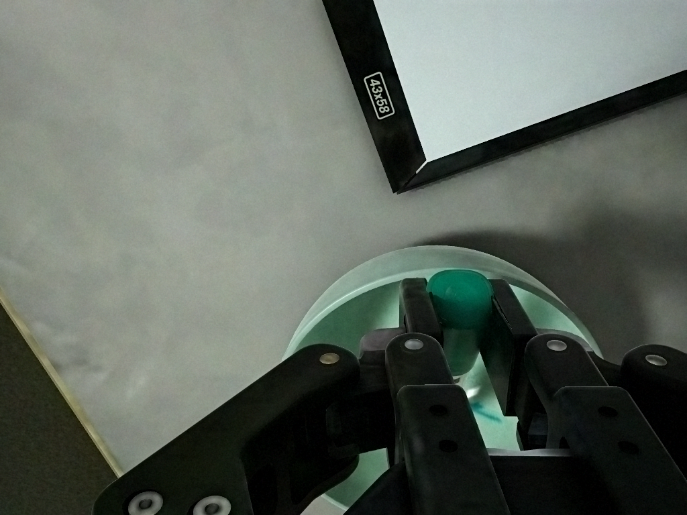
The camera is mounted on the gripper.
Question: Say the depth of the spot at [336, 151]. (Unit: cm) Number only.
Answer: 29.2

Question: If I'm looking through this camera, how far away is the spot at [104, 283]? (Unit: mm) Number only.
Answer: 330

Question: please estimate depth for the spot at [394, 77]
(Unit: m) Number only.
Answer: 0.260

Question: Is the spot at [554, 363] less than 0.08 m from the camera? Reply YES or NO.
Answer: NO

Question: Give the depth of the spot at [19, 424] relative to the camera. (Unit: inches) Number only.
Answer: 54.7

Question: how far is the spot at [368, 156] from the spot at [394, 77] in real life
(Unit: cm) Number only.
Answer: 4.5

